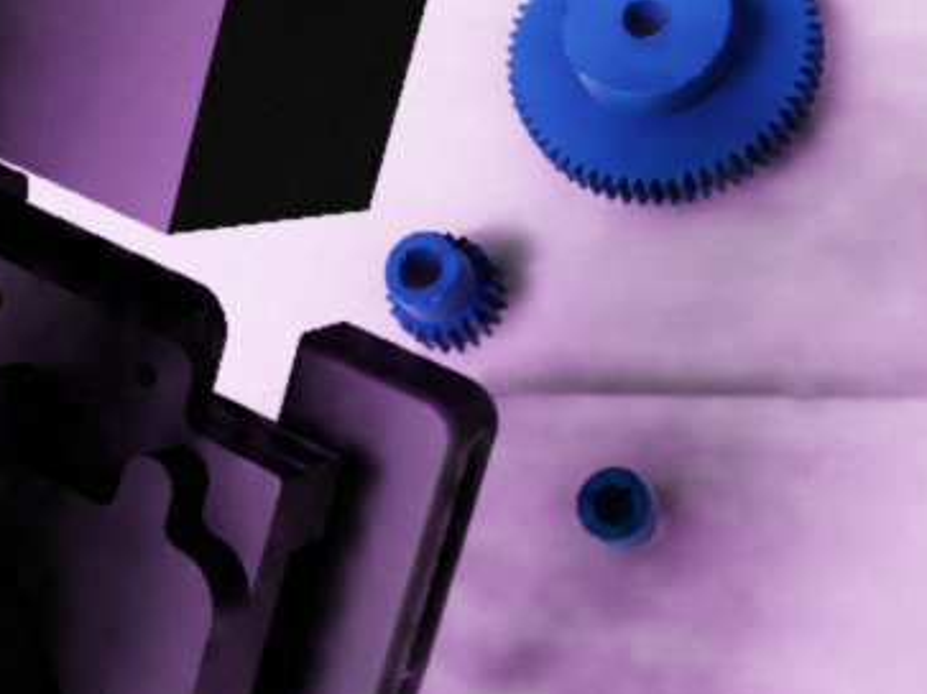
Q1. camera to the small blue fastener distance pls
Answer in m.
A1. That's 0.292 meters.

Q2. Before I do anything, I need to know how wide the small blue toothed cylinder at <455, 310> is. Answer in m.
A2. 0.022 meters or so.

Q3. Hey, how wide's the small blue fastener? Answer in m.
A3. Somewhere near 0.014 meters.

